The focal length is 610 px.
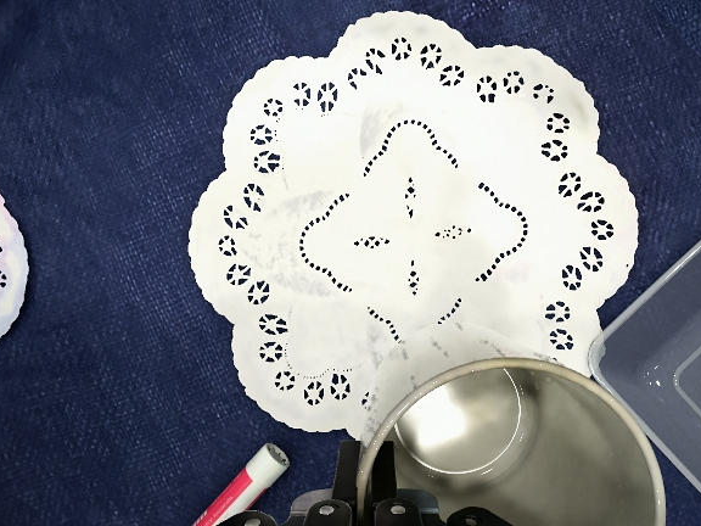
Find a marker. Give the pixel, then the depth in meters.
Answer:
(236, 493), 0.342 meters

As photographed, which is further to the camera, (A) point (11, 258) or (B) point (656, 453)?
(A) point (11, 258)

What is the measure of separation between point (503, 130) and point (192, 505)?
0.928 feet

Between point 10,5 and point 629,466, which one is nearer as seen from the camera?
point 629,466

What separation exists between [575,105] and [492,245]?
88 millimetres

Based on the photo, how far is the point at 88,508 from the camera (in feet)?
1.205

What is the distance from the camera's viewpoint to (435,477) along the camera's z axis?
0.950 ft

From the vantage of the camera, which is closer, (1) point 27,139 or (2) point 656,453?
(2) point 656,453

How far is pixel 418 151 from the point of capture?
348 mm

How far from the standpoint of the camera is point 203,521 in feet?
1.135

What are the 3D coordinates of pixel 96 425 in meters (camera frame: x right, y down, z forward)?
(-0.149, 0.096, 0.368)

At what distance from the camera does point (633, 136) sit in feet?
1.130

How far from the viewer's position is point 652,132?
34.4 centimetres

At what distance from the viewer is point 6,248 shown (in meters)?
0.369

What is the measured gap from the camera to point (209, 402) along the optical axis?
0.363 m

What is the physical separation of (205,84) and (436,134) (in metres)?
0.138

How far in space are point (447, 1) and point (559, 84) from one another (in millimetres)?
80

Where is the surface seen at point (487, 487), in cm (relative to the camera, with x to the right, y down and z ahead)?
(6.4, 10.5, 28.4)
